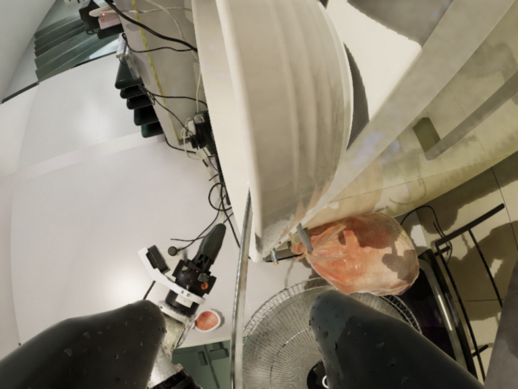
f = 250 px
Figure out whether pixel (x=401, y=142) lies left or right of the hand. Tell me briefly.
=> Right!
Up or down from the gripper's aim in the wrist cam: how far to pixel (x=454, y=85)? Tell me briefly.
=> Offset is 10.4 cm up.
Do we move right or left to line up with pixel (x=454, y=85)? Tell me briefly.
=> Right, judging by the image.
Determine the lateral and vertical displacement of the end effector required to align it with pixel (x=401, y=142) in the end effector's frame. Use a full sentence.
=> It's 13.7 cm right and 7.3 cm up in the gripper's frame.
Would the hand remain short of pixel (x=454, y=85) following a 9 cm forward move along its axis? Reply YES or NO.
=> NO.
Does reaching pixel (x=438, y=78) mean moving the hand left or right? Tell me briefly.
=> Right, judging by the image.
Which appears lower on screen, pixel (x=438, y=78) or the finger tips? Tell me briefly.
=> The finger tips are lower in the image.
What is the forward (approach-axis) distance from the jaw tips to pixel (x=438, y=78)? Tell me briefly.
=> Roughly 2.4 cm.
